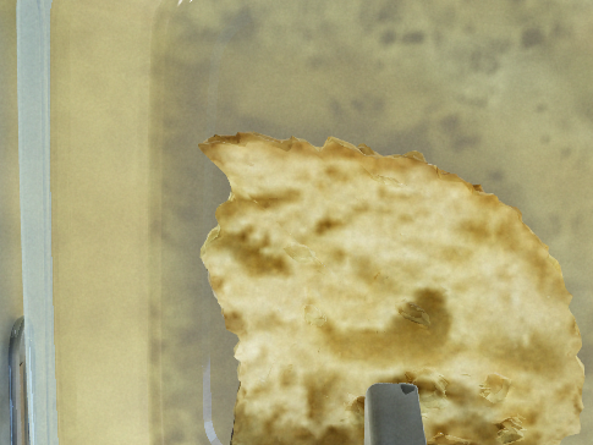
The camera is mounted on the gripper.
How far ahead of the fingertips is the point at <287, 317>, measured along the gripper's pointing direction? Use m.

0.065

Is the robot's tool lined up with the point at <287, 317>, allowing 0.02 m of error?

no

